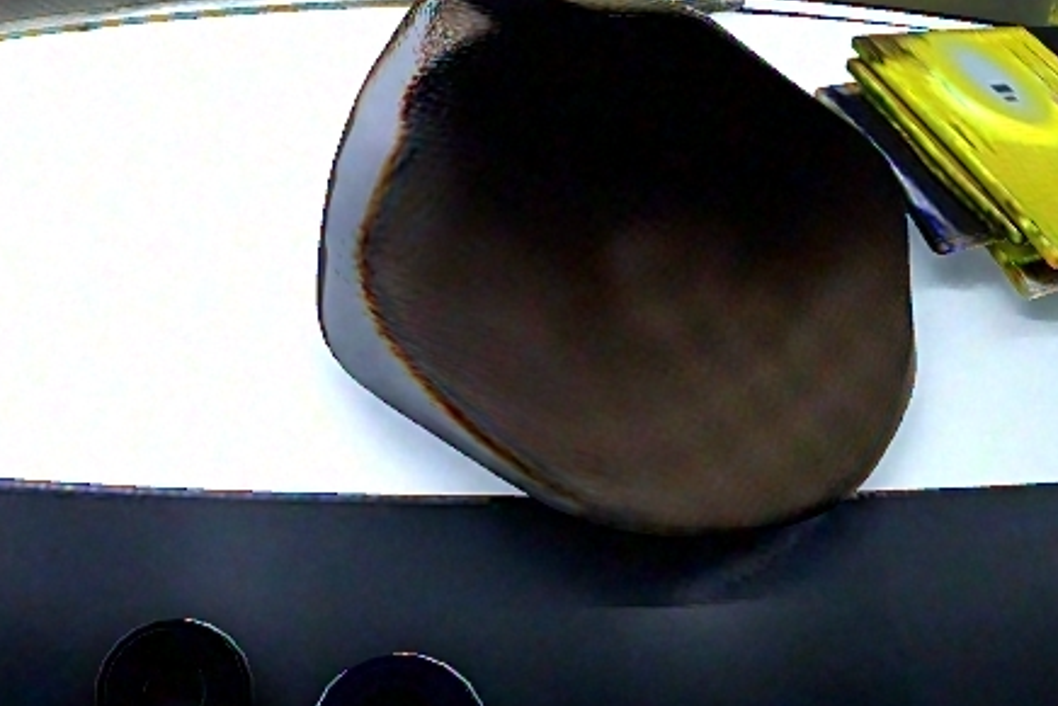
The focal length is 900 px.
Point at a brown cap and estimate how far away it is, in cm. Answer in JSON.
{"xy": [649, 369], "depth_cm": 28.6}
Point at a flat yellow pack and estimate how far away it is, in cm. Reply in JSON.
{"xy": [981, 90], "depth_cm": 41.5}
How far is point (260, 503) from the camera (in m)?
0.301
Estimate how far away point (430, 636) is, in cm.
27.1
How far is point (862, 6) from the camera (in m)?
0.551
